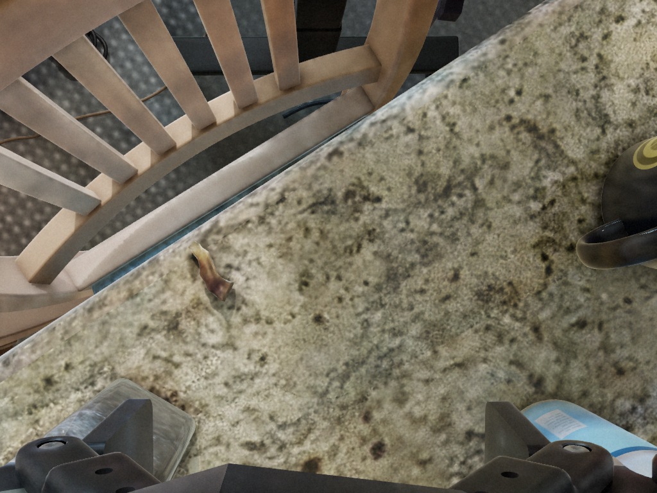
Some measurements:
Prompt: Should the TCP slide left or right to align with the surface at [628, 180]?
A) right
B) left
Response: A

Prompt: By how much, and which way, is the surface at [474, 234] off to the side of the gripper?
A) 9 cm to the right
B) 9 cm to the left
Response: A

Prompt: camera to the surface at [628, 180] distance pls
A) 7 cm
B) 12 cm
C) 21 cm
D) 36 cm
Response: D

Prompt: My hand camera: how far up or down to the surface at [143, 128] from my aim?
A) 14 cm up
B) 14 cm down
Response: A

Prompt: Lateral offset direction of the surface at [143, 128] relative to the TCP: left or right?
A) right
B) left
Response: B

